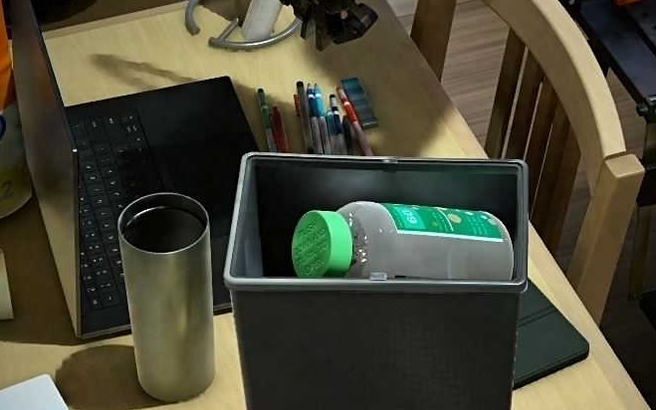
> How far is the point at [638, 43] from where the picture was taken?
Roughly 2.28 m.
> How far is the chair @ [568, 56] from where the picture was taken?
Roughly 2.12 m.
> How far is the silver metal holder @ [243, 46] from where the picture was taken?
Roughly 2.29 m.
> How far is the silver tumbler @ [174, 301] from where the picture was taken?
Roughly 1.81 m.
